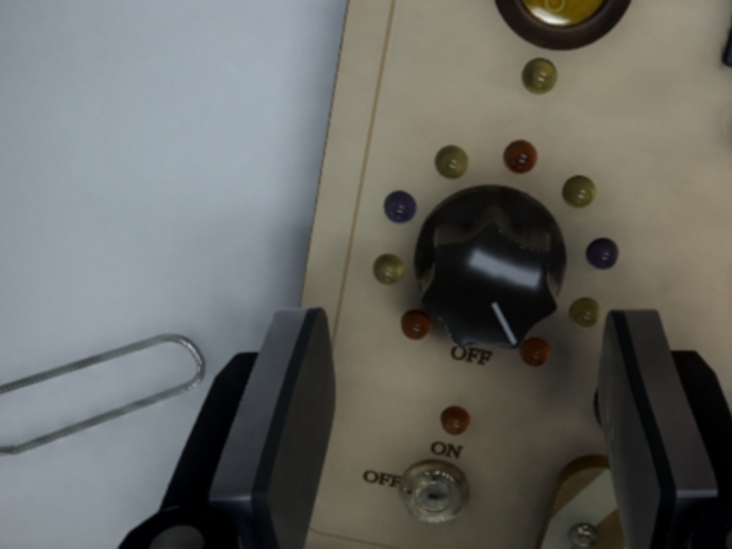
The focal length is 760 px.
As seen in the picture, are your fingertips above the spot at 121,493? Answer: yep
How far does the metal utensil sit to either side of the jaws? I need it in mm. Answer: left 112
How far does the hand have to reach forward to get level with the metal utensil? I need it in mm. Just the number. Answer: 34
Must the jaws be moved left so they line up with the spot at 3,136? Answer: yep
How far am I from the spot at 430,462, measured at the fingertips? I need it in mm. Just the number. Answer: 41
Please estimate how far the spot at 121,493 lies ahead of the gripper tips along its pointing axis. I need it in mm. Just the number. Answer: 33
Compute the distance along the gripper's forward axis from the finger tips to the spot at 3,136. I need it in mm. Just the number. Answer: 54
